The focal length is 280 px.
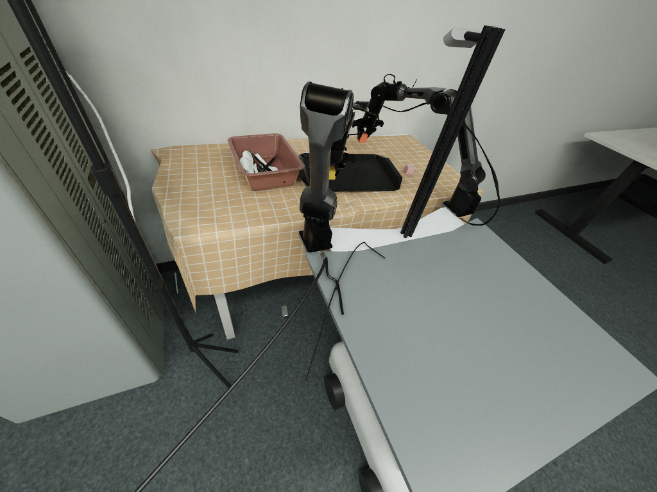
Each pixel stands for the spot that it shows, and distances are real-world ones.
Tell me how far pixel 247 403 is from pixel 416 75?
172.6 centimetres

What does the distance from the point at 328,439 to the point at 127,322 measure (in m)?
0.891

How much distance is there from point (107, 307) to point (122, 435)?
0.602m

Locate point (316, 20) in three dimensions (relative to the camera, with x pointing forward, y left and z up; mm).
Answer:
(1067, 45, 865)

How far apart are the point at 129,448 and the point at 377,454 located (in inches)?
36.24

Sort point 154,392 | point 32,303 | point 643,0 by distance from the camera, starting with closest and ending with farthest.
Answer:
point 32,303, point 154,392, point 643,0

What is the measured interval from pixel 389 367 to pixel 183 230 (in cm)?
68.8

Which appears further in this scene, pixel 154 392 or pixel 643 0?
pixel 643 0

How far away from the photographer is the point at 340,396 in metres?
1.146

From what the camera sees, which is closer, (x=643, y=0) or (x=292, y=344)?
(x=292, y=344)

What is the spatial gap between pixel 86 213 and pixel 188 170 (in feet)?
1.176

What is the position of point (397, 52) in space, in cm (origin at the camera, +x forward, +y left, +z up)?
(127.0, -31.4, 88.0)

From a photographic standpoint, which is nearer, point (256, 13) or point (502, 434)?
point (502, 434)

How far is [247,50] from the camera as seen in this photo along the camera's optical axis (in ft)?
3.440

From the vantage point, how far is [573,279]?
199.3 centimetres

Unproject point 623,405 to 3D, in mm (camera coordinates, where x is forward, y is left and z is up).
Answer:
(615, -651, -353)

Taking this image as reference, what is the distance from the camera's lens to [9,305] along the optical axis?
703mm

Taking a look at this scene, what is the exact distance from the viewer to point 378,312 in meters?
0.710

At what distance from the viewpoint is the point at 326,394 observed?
126.2 centimetres

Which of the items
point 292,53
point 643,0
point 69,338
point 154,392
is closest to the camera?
point 69,338

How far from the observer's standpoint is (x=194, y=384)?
122.9cm

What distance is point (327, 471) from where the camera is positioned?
107.0 cm

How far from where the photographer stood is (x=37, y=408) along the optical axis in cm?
101.4
